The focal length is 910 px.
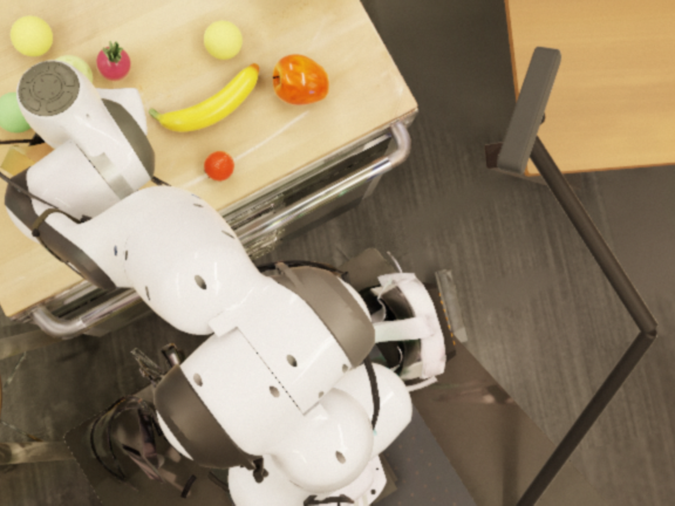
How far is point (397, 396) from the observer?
112.8 centimetres

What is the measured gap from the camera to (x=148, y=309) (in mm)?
1982

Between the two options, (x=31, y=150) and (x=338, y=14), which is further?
(x=338, y=14)

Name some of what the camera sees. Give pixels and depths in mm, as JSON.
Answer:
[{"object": "apple", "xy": [299, 80], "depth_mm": 1376}, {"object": "red radish", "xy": [117, 68], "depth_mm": 1381}, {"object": "yellow banana", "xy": [184, 121], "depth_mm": 1396}, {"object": "yellow ball", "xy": [34, 35], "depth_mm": 1376}]

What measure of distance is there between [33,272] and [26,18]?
37.9 cm

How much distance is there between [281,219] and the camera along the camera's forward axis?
4.736 ft

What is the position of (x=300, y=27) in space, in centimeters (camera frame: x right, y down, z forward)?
(-5.9, -36.0, 146.5)

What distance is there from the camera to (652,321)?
1.24 meters

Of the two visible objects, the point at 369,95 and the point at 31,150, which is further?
the point at 369,95

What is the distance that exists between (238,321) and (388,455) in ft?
2.47

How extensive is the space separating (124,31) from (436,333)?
687 mm

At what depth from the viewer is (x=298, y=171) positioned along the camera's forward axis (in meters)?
1.45

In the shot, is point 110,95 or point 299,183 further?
point 299,183

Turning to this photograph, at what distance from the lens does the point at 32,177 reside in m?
1.06

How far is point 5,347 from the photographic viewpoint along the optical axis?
5.913 feet

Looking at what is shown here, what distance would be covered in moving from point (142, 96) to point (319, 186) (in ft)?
1.15

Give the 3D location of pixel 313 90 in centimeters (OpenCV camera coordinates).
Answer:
(-3.6, -24.6, 139.1)

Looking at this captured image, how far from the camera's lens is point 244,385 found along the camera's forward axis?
80.6 centimetres
